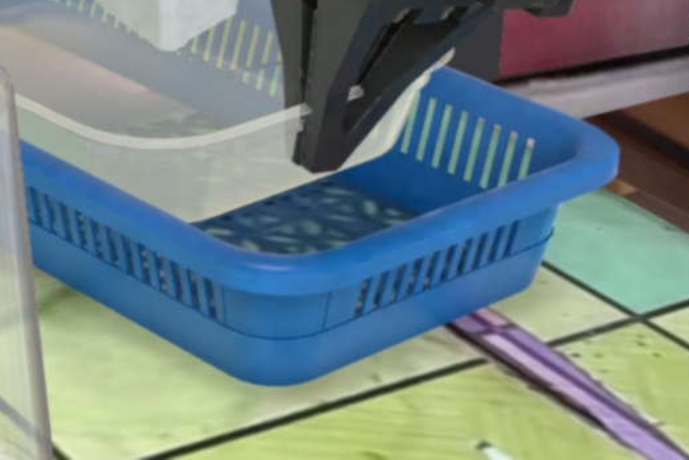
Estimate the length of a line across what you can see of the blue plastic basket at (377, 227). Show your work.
Real span ≈ 16.7 cm
Opposite edges: (56, 279), (604, 185)
Apparent span = √((604 - 56)² + (279 - 185)²) = 556 px
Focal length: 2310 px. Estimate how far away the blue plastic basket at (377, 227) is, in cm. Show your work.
Distance from the camera = focal length · real span / apparent span = 2310 · 16.7 / 556 = 69.4 cm
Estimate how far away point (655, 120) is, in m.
1.407
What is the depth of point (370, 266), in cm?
62.7
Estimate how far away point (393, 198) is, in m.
0.770
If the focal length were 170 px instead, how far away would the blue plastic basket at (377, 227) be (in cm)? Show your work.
Distance from the camera = focal length · real span / apparent span = 170 · 16.7 / 556 = 5.1 cm
